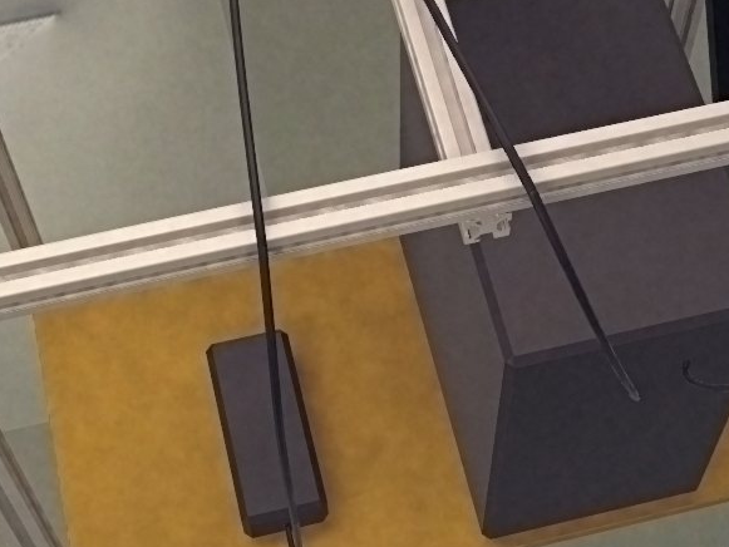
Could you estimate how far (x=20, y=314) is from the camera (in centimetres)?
69.8

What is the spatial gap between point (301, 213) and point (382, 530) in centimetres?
55.0

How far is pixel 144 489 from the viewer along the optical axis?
48.47 inches

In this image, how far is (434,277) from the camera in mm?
1160

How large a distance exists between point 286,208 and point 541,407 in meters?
0.350

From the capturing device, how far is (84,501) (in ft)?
4.029

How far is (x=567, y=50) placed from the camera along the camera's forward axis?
1035 millimetres

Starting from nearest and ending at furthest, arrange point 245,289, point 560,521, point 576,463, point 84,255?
point 84,255 < point 576,463 < point 560,521 < point 245,289

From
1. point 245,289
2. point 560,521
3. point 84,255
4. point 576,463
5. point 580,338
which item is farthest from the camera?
point 245,289

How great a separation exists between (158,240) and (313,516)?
1.743 ft

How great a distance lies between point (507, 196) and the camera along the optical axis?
70.6 centimetres

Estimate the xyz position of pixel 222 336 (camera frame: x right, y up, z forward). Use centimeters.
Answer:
(-10.5, -4.7, 128.5)

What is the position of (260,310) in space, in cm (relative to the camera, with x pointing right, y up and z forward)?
(-7.8, -2.8, 129.4)

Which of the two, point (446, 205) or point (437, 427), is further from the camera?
point (437, 427)

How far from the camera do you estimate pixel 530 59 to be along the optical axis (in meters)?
1.032

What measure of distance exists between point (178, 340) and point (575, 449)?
34.1cm

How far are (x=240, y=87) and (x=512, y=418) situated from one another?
0.365m

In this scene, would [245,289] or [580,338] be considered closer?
[580,338]

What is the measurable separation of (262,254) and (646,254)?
0.344m

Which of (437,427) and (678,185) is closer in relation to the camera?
(678,185)

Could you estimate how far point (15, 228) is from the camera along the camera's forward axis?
48.52 inches

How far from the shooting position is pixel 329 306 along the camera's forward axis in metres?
1.295

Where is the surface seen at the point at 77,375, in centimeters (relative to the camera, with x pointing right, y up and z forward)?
(-21.0, -7.5, 127.2)
